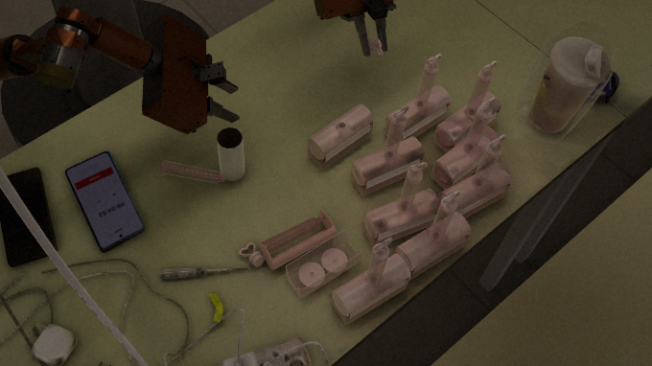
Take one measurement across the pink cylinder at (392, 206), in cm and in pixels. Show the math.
Real size ≈ 11.7 cm
Edge pixels: (363, 218), (433, 191)
Size in pixels = √((433 - 363)² + (218 - 191)²) = 75 px
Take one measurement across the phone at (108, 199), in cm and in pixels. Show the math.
Real size ≈ 7.8 cm
Edge pixels: (82, 212), (128, 190)
Size in pixels = √((128 - 82)² + (212 - 190)²) = 51 px
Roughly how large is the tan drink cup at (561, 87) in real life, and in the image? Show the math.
Real size ≈ 22.6 cm
Edge pixels: (531, 140), (598, 24)
Size in pixels = √((598 - 531)² + (140 - 24)²) = 134 px
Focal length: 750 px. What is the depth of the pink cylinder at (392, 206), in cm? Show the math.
Distance = focal length × real size / size in pixels = 750 × 11.7 / 75 = 117.0 cm
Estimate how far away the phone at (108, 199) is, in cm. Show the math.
Distance = focal length × real size / size in pixels = 750 × 7.8 / 51 = 114.7 cm
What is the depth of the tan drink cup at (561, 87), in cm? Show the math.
Distance = focal length × real size / size in pixels = 750 × 22.6 / 134 = 126.5 cm
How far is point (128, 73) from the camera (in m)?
1.684
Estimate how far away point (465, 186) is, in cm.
116.0
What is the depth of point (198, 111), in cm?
105.2
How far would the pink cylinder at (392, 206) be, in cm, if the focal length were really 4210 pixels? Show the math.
Distance = focal length × real size / size in pixels = 4210 × 11.7 / 75 = 656.8 cm
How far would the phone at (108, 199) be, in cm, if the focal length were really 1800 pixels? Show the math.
Distance = focal length × real size / size in pixels = 1800 × 7.8 / 51 = 275.3 cm
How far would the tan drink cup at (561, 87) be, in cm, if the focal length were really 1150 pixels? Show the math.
Distance = focal length × real size / size in pixels = 1150 × 22.6 / 134 = 194.0 cm
